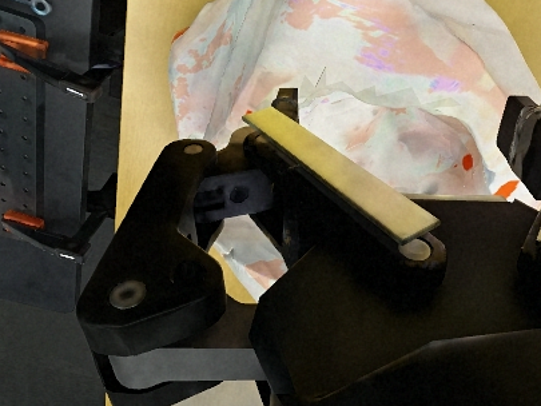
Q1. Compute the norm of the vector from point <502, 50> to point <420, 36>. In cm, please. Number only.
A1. 7.5

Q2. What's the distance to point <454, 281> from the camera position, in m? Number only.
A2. 0.076

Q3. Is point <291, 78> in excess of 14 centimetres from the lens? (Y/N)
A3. Y

